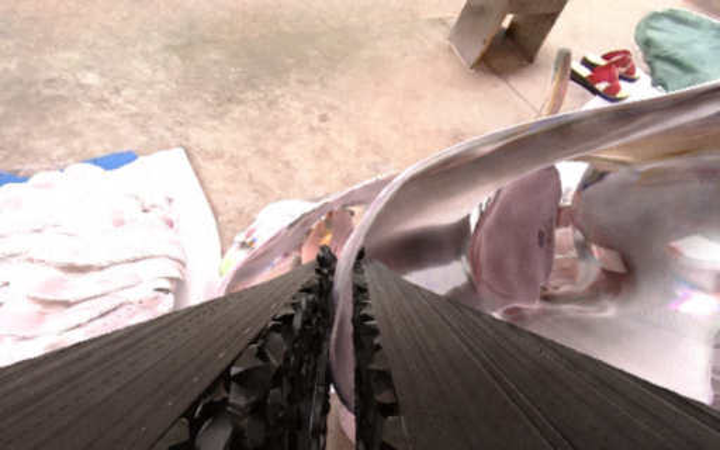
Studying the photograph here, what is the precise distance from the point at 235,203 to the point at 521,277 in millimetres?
679

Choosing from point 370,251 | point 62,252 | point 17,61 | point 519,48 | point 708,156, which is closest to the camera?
point 370,251

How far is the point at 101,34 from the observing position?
92.8 centimetres

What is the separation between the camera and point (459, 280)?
0.430 ft

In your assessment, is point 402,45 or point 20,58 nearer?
point 20,58

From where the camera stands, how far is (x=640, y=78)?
125.4cm

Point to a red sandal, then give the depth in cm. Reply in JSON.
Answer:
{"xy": [603, 82], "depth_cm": 120.1}

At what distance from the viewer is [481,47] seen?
107.2 centimetres

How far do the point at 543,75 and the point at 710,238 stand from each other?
1.238 metres

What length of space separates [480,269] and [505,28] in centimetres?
152.4

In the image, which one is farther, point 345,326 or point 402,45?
point 402,45

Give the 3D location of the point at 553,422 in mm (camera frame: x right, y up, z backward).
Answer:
(10, -10, -17)

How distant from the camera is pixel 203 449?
0.062 feet

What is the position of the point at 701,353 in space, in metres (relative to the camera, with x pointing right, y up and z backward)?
(0.158, -0.060, -0.153)

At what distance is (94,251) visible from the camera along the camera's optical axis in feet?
1.571

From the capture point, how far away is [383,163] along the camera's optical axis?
0.863 meters

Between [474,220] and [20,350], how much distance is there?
0.827 metres

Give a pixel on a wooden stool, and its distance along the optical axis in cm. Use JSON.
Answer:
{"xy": [533, 24], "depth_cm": 114.6}

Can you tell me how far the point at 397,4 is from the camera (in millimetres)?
1277
